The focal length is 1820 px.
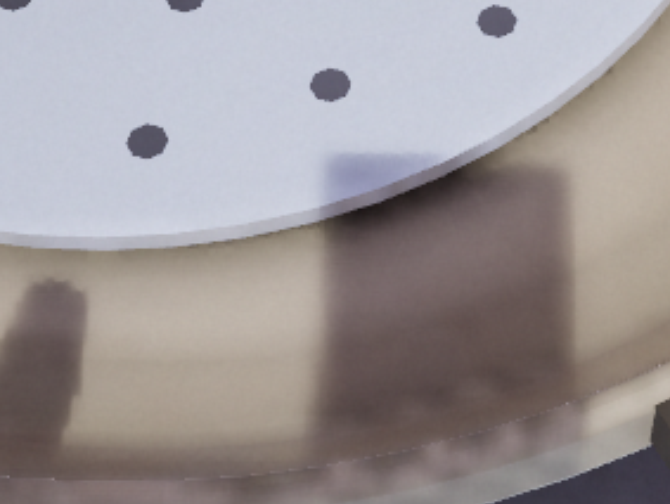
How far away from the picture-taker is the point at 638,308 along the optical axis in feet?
0.692

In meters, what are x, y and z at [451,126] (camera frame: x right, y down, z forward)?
(0.014, -0.015, 0.219)

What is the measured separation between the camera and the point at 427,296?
217 millimetres

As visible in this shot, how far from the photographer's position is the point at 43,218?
0.217 m

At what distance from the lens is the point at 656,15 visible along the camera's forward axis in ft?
0.753

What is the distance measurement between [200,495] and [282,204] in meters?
0.046

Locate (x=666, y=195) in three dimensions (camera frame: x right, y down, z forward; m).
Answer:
(0.041, -0.007, 0.222)

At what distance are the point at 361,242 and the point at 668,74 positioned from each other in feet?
0.152

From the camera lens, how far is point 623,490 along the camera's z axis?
0.251 metres

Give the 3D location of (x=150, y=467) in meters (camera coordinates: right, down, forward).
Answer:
(-0.020, 0.023, 0.198)

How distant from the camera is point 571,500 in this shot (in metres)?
0.250

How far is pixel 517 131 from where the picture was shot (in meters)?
0.222

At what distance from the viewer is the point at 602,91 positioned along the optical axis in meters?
0.231

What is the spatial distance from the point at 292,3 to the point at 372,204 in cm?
2.8

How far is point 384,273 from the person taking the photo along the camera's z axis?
0.219 metres
